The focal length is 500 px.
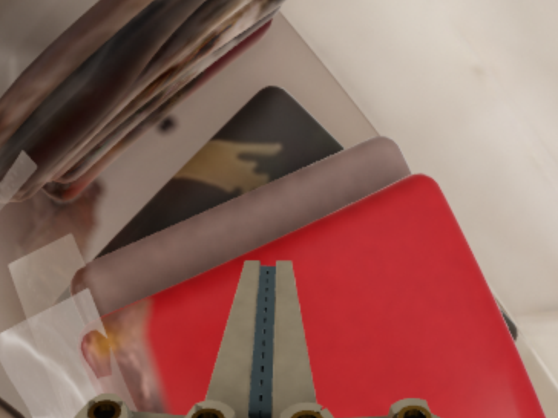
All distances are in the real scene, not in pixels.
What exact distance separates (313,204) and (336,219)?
0.031 meters

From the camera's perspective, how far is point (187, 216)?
270 millimetres

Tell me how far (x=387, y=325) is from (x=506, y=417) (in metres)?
0.086

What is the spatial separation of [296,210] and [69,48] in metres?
0.146

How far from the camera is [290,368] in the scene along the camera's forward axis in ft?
0.327

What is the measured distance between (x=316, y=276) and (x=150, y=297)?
0.071 metres

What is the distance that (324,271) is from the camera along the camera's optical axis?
0.216 meters

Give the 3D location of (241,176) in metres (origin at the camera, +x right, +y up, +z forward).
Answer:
(-0.021, 0.018, 0.282)

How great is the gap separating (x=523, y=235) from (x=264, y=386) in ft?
0.847

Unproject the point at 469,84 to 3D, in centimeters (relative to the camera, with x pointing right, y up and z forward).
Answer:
(10.6, 6.8, 25.9)

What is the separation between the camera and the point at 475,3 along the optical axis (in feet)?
0.721

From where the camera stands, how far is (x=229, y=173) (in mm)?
280

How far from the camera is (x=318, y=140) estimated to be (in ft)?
0.980

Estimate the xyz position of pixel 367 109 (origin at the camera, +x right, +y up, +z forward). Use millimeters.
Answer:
(64, 72, 355)

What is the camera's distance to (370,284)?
0.723ft

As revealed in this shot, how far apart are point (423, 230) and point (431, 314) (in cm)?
4.0

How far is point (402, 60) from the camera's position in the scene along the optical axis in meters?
0.291

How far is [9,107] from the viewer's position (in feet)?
0.419
